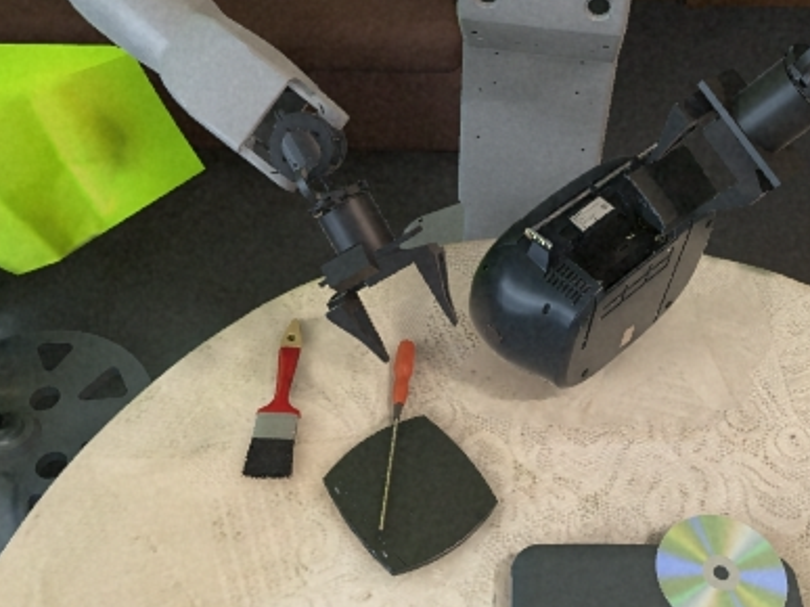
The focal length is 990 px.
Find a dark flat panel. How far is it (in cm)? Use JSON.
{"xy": [457, 499], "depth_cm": 98.8}
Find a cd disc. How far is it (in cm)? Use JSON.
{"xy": [721, 543], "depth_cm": 94.0}
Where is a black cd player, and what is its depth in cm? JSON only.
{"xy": [564, 325], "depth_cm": 95.6}
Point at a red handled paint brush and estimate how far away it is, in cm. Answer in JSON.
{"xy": [279, 463], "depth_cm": 100.8}
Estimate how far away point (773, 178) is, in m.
0.78
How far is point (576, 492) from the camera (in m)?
1.01
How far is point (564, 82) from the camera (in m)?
1.20
